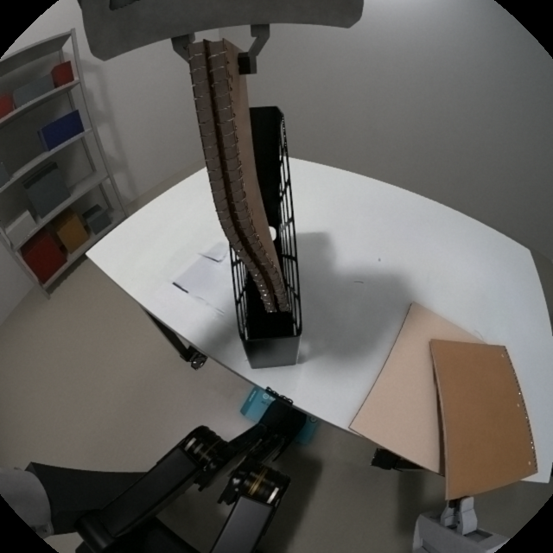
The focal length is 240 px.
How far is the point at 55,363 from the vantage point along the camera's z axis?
1016 millimetres

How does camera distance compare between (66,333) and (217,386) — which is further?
(66,333)

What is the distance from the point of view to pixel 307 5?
3.38 inches

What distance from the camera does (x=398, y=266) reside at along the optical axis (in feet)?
1.592

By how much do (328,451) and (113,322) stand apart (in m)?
1.363

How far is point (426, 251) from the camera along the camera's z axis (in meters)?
0.516

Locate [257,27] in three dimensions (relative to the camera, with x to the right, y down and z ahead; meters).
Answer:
(-0.013, -0.176, 0.106)

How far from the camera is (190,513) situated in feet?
2.011

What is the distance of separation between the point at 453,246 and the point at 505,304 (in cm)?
21.4

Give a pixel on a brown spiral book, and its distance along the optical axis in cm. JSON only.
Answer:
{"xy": [497, 425], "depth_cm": 20.3}

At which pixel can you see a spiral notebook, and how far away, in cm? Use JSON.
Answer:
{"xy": [235, 138], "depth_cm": 12.7}

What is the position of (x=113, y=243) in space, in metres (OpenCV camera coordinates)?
(-0.454, -0.093, 0.568)

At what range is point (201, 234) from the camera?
0.568 m

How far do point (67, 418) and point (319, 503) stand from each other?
1.330 m

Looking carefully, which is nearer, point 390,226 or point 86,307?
point 390,226

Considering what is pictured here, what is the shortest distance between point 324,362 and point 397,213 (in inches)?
19.36

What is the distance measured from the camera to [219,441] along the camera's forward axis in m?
0.446

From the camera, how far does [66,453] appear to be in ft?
2.226

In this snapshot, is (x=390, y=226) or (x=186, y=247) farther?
(x=390, y=226)

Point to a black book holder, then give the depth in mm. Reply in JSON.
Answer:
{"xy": [266, 334], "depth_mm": 387}
